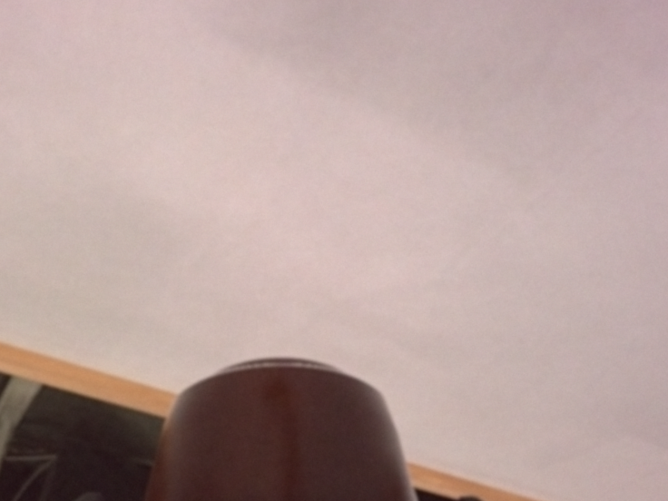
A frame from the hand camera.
the spot at (319, 145) range from camera = 8 inches
camera-to-brown pod @ (275, 470) distance = 4 inches
depth reading for the spot at (604, 472) = 15 inches
the spot at (604, 191) z distance from camera = 9 inches
the brown pod @ (275, 470) to the spot at (604, 191) straight line = 7 inches
additional distance the spot at (510, 441) beyond the spot at (183, 164) = 6 inches
estimated depth of the spot at (653, 148) = 8 inches
